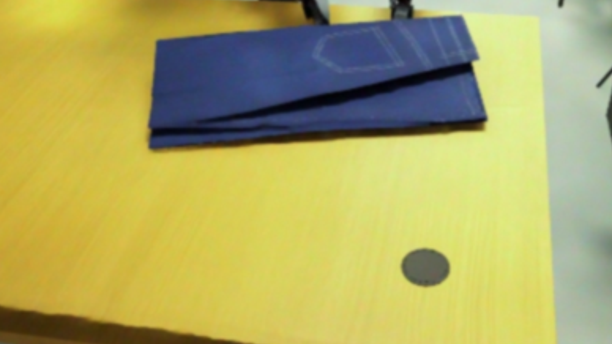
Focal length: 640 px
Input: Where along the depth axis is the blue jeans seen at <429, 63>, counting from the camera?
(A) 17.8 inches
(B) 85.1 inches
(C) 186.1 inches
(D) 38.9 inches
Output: (D)
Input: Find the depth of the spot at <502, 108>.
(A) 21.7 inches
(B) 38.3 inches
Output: (B)
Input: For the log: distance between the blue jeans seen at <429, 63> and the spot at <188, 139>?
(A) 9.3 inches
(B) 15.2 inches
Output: (B)
